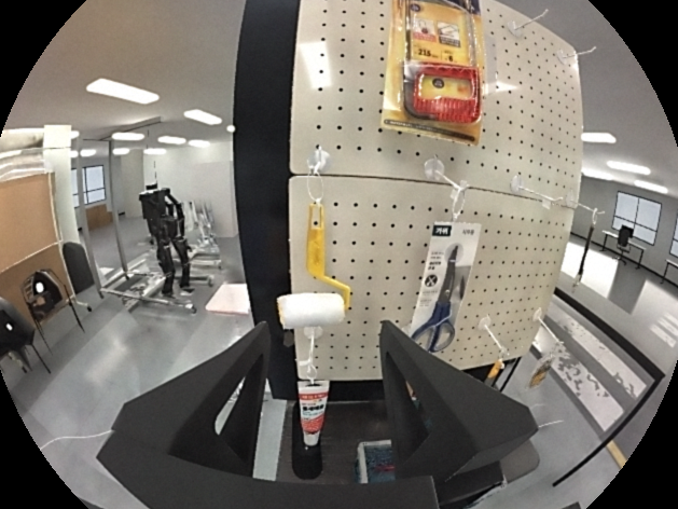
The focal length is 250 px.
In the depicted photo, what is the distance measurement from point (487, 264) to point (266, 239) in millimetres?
410

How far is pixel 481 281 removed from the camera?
40.5 centimetres

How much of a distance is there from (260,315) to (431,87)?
523 millimetres

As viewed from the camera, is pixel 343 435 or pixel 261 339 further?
pixel 343 435

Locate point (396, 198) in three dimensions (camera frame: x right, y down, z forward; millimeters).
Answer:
(85, -82, 351)

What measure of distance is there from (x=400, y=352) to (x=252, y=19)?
0.509 m

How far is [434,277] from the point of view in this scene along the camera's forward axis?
0.981 feet

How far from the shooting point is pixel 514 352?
48.5 centimetres

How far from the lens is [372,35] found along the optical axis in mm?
260

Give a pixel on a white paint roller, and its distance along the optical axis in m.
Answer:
[301,307], 0.291 m

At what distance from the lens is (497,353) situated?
1.567ft

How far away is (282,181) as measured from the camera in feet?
1.288

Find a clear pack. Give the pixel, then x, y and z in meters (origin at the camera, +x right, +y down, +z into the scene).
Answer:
(535, 376), at (0.464, 0.289, 0.399)

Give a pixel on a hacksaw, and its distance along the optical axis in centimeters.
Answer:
(441, 43), 20.5 centimeters

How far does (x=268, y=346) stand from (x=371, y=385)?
2.142 feet

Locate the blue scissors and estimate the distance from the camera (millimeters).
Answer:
(432, 320), 319 millimeters

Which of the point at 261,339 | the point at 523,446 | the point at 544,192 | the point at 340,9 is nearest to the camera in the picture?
the point at 261,339

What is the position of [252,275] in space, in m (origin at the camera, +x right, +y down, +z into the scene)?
(-0.172, 0.042, 0.470)

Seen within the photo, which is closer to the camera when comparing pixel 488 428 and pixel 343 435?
pixel 488 428

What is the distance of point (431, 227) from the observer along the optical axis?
0.367m

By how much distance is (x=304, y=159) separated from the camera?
12.89 inches
